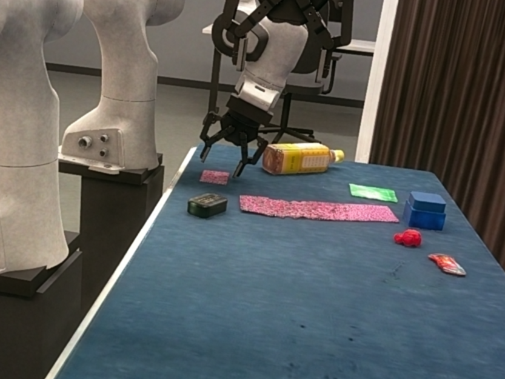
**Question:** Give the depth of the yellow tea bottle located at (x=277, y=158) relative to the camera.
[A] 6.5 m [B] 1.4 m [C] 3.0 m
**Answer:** [B]

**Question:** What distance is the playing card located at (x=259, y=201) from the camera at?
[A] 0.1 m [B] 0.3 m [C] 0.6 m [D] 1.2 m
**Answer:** [D]

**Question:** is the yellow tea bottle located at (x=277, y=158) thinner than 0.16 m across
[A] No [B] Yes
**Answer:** [B]

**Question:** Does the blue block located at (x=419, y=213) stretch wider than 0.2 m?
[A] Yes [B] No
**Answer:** [B]

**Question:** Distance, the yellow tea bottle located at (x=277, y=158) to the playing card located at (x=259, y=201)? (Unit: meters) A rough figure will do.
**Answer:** 0.2 m

